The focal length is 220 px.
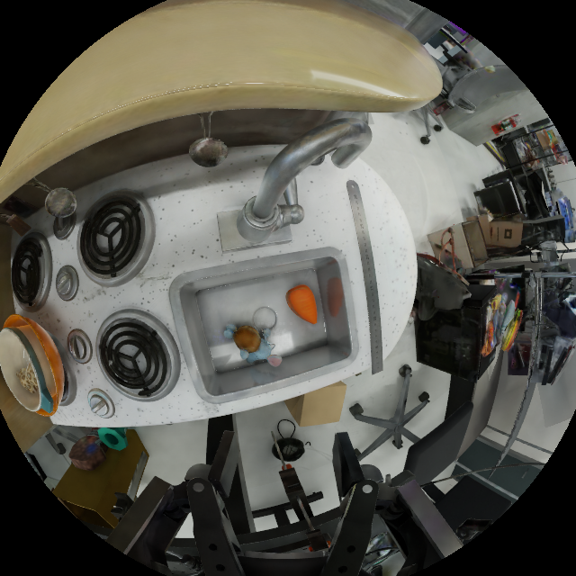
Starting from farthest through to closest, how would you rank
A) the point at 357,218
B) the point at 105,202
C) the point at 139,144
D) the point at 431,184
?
the point at 431,184 → the point at 357,218 → the point at 105,202 → the point at 139,144

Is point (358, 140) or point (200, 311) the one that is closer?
point (358, 140)

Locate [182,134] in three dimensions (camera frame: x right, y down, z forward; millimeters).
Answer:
(-134, -194, 201)

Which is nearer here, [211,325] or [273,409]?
[211,325]

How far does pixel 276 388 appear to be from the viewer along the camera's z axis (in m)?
0.286

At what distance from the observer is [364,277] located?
12.63 inches

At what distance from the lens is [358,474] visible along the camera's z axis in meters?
0.069

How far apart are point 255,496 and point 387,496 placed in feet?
4.638

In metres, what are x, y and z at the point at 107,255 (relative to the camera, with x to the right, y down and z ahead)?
(-0.231, -0.042, 0.206)

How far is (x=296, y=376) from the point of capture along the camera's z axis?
29.2 cm

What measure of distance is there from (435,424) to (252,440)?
4.915 feet

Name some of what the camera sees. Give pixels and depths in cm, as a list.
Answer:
- orange toy food (303, 304): 34.6 cm
- faucet (327, 141): 10.2 cm
- office chair (454, 431): 59.6 cm
- sink (209, 314): 32.3 cm
- metal ruler (364, 232): 32.1 cm

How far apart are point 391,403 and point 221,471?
133.8 cm

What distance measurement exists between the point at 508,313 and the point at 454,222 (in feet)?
3.057

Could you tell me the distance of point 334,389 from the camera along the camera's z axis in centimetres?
74.7

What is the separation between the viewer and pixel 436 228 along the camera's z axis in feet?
3.760

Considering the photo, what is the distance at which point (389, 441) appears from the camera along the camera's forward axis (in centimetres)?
108.5

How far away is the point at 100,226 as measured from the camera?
0.209m
